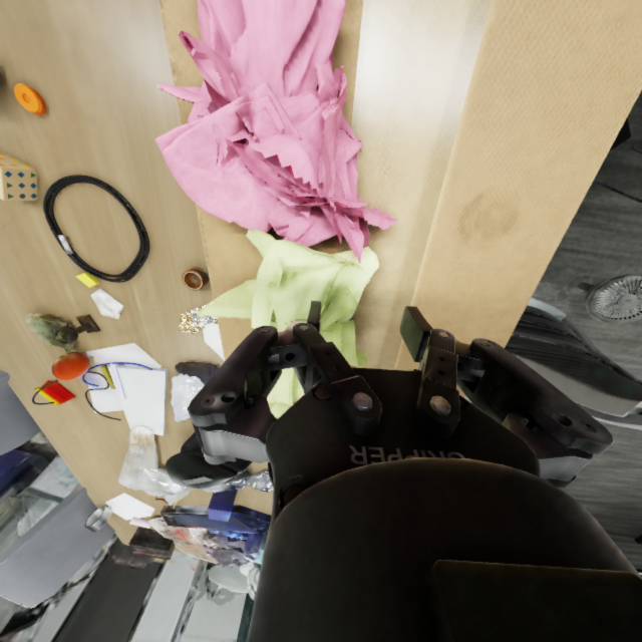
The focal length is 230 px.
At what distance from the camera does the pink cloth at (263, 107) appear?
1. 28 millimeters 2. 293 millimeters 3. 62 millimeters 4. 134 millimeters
4
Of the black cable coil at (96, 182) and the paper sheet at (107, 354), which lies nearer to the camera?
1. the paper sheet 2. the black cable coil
2
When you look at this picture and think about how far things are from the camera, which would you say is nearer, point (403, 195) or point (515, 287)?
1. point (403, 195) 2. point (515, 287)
1
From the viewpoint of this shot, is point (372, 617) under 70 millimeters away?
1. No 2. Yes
2
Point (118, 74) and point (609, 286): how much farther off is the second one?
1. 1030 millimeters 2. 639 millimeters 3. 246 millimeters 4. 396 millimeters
2
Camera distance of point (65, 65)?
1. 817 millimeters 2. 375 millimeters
2
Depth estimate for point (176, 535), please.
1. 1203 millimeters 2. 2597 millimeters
1
